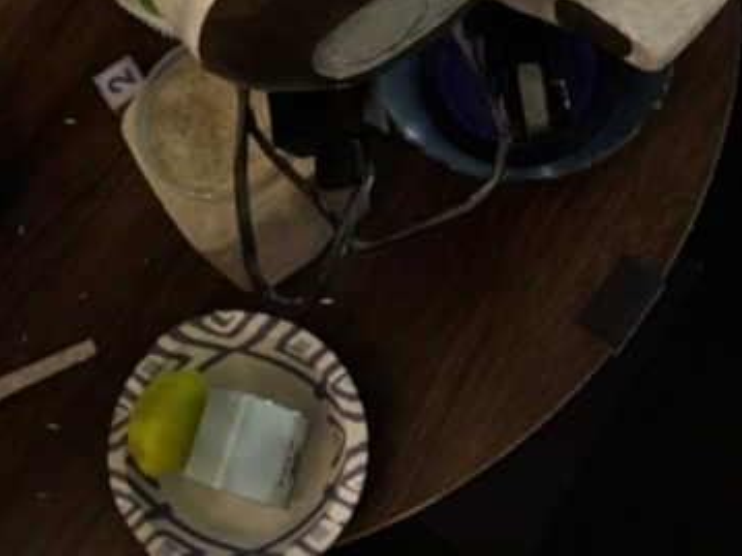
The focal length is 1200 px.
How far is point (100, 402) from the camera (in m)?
0.73
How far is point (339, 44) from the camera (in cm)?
34.0
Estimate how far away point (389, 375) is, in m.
0.70
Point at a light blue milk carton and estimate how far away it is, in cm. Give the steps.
Pixel: (246, 447)
Edge pixels: (234, 496), (264, 401)
Apparent span = √((264 − 234)² + (496 − 401)²) = 100 px
Actual span ≈ 5.1 cm
Distance from the camera = focal length × actual span / apparent span = 1200 × 5.1 / 100 = 61.2 cm
